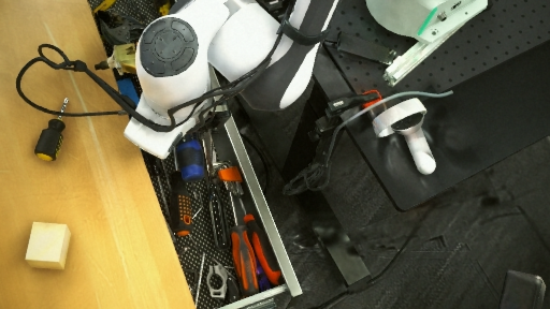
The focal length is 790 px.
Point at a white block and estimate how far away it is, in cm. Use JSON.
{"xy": [42, 239], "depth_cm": 103.3}
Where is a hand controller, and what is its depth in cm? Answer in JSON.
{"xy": [404, 113], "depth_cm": 127.8}
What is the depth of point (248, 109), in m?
2.119
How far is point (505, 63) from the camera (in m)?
1.447
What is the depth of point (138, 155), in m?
1.143
